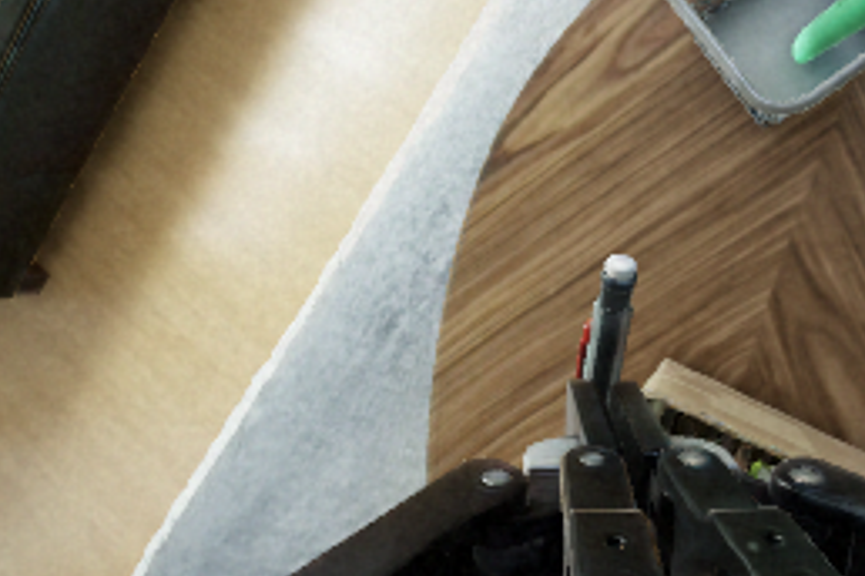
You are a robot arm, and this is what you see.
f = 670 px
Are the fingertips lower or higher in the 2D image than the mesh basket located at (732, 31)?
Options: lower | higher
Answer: lower
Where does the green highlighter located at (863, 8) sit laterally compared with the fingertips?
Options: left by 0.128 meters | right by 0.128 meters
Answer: right by 0.128 meters
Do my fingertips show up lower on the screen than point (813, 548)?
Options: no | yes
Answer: no
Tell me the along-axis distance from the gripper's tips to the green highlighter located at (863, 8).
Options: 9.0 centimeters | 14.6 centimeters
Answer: 14.6 centimeters
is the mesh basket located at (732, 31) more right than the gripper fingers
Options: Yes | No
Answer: Yes
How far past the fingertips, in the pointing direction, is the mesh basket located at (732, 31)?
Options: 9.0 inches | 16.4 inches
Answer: 9.0 inches
